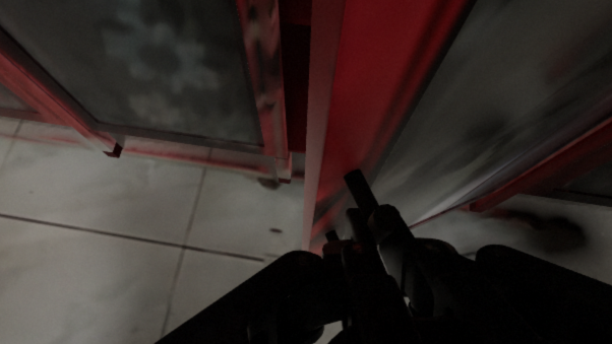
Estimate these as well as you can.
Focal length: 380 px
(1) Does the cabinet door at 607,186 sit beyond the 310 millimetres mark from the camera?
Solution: yes
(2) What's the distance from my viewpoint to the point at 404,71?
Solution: 98 millimetres
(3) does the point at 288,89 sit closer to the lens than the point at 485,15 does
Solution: no
